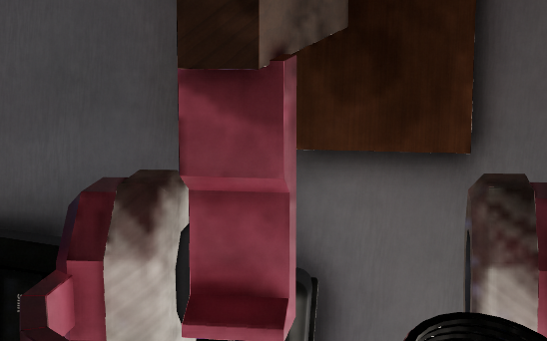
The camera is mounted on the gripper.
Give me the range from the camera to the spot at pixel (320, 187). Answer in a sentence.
In this image, the depth of the spot at pixel (320, 187) is roughly 41.1 centimeters.
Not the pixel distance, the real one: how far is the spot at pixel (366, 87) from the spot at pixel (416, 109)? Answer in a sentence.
The segment joining the spot at pixel (366, 87) and the spot at pixel (416, 109) has a length of 1.9 centimeters.
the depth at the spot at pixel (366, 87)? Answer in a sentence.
The camera is separated from the spot at pixel (366, 87) by 38.9 centimeters.
